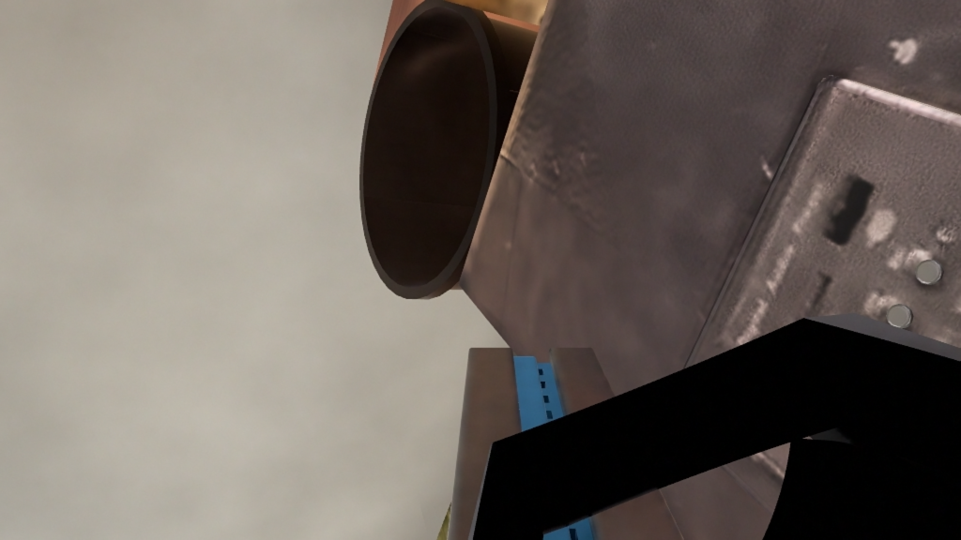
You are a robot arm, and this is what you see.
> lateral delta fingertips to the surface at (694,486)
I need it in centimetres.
Right: 4.5 cm
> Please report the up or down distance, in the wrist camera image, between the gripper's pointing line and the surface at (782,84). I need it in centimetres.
Up: 4.4 cm
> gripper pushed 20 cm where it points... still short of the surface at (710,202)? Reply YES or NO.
NO
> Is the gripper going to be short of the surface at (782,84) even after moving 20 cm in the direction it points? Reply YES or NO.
NO
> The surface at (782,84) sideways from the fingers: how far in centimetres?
Right: 6.0 cm
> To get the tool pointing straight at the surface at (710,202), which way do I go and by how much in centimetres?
Right: 4.9 cm, up: 1.7 cm
